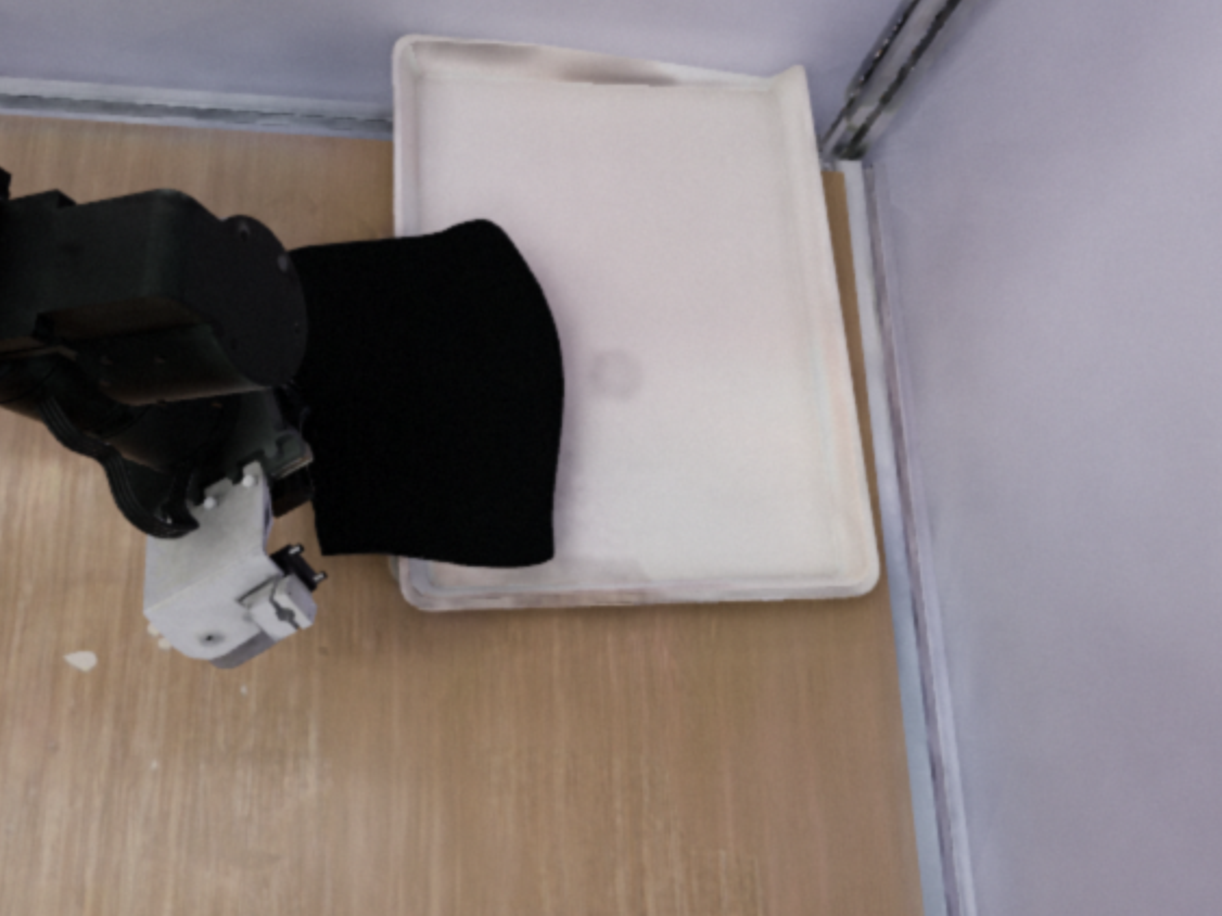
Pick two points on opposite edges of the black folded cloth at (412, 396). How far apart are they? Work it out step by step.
Actual span: about 14.6 cm
Opposite edges: (306, 400), (563, 391)
Apparent span = sqrt((563 - 306)^2 + (400 - 391)^2) = 257 px
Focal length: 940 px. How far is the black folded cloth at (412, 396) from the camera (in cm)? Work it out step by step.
Depth = focal length * actual span / apparent span = 940 * 14.6 / 257 = 53.4 cm
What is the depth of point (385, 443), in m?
0.53
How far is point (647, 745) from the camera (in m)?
0.55
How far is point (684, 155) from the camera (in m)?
0.66
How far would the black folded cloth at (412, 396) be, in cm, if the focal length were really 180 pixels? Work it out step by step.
Depth = focal length * actual span / apparent span = 180 * 14.6 / 257 = 10.2 cm
